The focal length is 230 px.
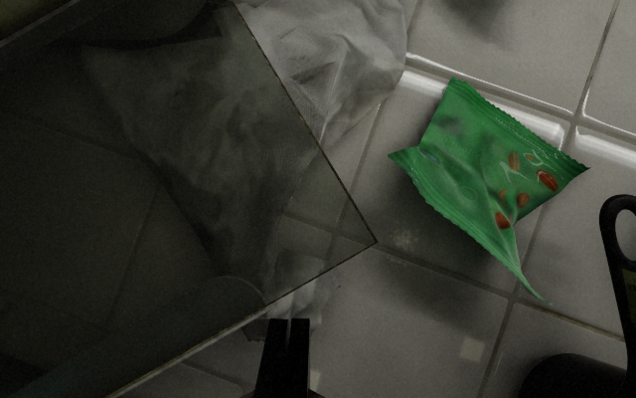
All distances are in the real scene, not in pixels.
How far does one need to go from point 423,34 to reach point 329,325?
0.605 ft

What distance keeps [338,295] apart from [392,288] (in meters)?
0.03

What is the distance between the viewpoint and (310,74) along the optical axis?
0.360 feet

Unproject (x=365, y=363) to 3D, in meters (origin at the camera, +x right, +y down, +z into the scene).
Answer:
(0.028, 0.098, 0.138)

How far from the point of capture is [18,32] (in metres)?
0.12

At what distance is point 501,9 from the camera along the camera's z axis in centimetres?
14.1

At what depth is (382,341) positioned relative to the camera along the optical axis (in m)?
0.14

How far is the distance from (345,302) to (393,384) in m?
0.06

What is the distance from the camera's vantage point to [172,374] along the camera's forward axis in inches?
5.48

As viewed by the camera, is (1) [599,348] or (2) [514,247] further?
(1) [599,348]

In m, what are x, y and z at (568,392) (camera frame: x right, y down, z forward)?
(0.119, 0.092, 0.111)

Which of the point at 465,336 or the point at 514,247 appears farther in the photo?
the point at 465,336

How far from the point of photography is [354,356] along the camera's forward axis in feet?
0.45

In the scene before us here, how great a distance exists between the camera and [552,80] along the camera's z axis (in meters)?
0.14

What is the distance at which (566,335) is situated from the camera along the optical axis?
5.39 inches

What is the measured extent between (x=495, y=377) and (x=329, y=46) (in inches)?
7.97
